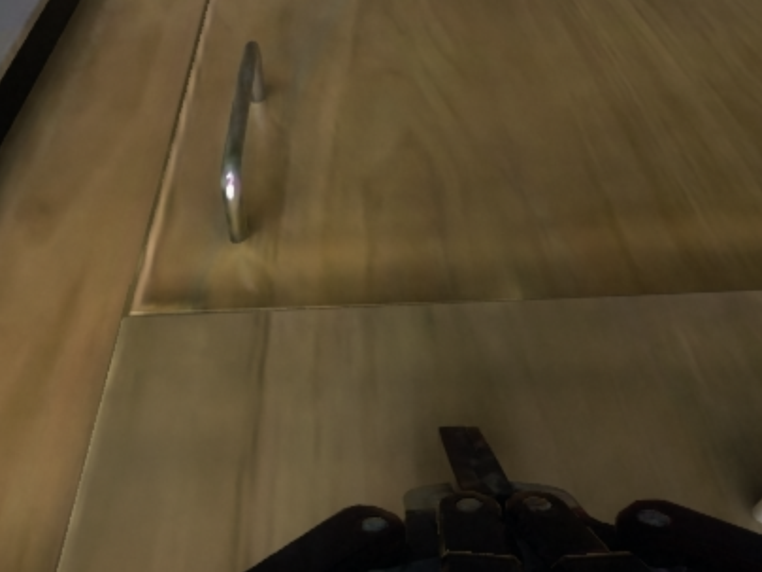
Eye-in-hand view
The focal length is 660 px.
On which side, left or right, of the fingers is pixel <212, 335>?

left

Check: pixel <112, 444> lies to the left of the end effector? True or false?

true

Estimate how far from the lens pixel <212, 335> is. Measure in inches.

about 8.5 inches

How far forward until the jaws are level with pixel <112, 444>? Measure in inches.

about 0.7 inches

